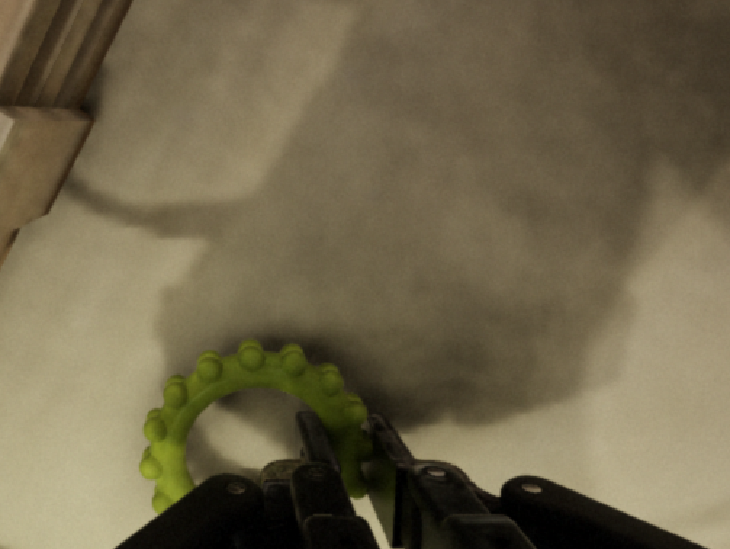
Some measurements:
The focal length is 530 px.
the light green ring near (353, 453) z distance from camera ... 0.153 m
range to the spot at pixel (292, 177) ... 0.147 m
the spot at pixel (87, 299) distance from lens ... 0.144 m
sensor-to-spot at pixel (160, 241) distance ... 0.144 m
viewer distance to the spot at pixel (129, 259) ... 0.143 m
